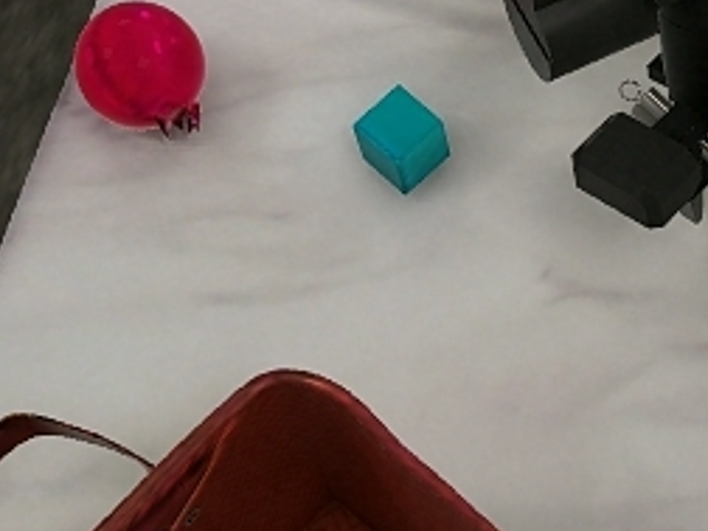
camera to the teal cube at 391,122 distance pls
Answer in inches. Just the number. 46.7
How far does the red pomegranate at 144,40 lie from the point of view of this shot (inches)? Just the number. 47.2
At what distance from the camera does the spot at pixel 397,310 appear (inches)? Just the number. 46.3
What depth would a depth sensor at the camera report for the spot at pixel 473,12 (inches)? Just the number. 49.7
